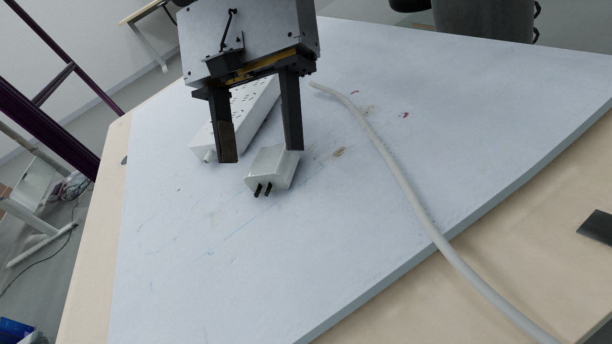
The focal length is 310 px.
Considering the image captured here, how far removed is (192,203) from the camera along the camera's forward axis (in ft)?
1.248

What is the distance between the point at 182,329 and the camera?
253 millimetres

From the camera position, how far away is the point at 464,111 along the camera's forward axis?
29.1 cm

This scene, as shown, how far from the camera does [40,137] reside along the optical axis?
134.3cm

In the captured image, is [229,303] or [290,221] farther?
[290,221]

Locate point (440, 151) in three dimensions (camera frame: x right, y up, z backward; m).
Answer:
(0.118, 0.018, -0.269)

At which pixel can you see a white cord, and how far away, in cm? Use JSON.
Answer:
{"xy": [516, 316], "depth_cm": 17.0}

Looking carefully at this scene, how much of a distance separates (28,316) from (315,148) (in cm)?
198.5

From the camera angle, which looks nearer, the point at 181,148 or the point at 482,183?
the point at 482,183

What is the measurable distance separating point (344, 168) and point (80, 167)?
1620 millimetres

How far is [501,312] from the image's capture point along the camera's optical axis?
0.573 ft

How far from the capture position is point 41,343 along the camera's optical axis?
4.295ft

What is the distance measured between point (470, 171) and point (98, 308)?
16.07 inches

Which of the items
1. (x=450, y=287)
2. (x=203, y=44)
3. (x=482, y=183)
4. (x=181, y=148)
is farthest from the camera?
(x=181, y=148)

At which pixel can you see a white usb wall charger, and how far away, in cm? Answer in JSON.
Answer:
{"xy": [262, 169], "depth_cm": 31.6}

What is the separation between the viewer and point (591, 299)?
0.562 feet

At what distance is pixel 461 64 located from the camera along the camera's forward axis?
0.344 meters

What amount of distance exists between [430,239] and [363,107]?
19.6 cm

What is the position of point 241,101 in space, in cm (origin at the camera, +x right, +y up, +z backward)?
(-9.8, 10.7, -46.4)
